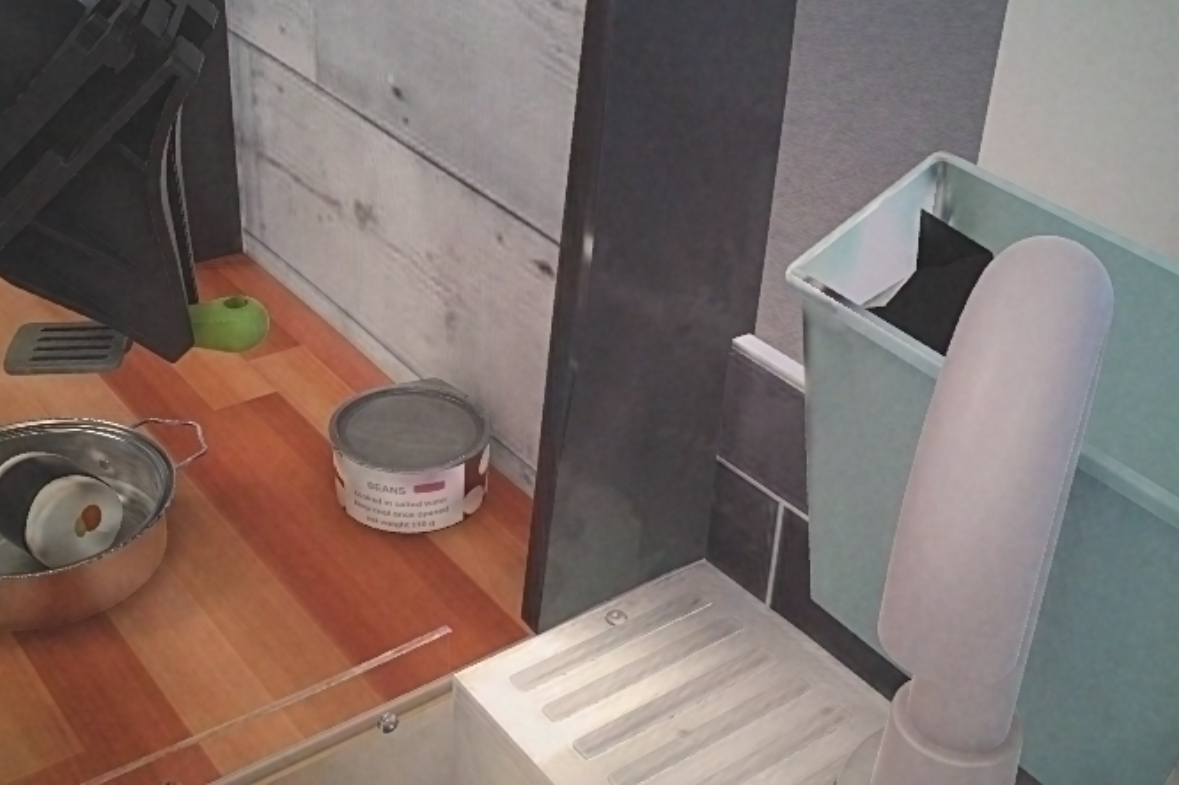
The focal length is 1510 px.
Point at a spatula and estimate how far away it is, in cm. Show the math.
Pixel: (55, 355)
Edge pixels: (7, 349), (130, 345)
Span in pixels = sqrt((130 - 7)^2 + (349 - 345)^2) = 123 px
Physical span: about 4.4 cm
Depth = focal length * physical span / span in pixels = 1510 * 4.4 / 123 = 54.0 cm
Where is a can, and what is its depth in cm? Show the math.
Pixel: (405, 502)
Edge pixels: (337, 490), (487, 488)
Span in pixels = sqrt((487 - 337)^2 + (490 - 488)^2) = 150 px
Physical span: about 5.9 cm
Depth = focal length * physical span / span in pixels = 1510 * 5.9 / 150 = 59.4 cm
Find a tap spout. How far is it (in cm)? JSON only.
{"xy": [975, 652], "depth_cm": 27.0}
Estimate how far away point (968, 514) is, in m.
0.26
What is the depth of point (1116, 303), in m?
0.40
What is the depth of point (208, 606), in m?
0.54
